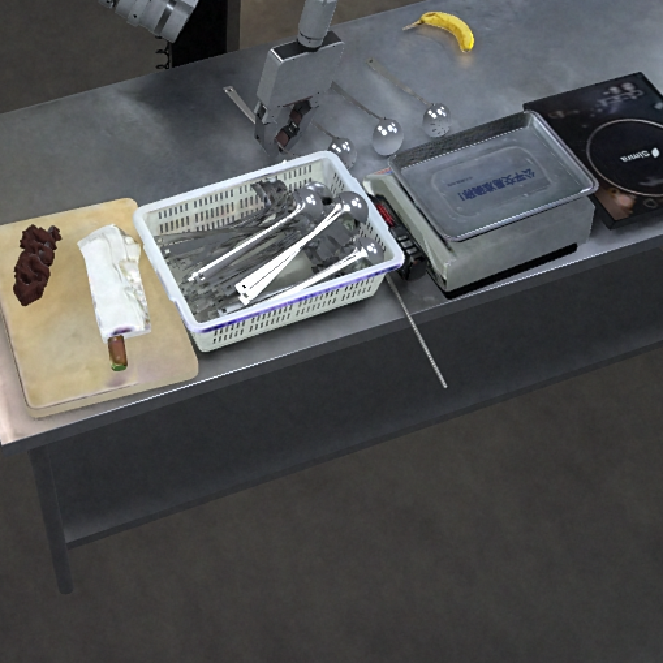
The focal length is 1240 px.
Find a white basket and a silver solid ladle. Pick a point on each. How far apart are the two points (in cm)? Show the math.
White basket: pixel (147, 219), depth ~ 233.5 cm
Silver solid ladle: pixel (392, 132), depth ~ 252.6 cm
Gap across the image ~ 52.7 cm
Depth gap = 252.6 - 233.5 = 19.1 cm
Straight-line distance = sqrt(gap across the image**2 + depth gap**2) = sqrt(52.7**2 + 19.1**2) = 56.1 cm
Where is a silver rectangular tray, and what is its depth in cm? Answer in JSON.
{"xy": [507, 159], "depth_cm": 238.6}
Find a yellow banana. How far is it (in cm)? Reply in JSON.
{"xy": [459, 29], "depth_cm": 276.7}
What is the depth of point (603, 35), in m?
2.797
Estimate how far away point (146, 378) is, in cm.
219.9
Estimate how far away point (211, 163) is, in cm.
255.7
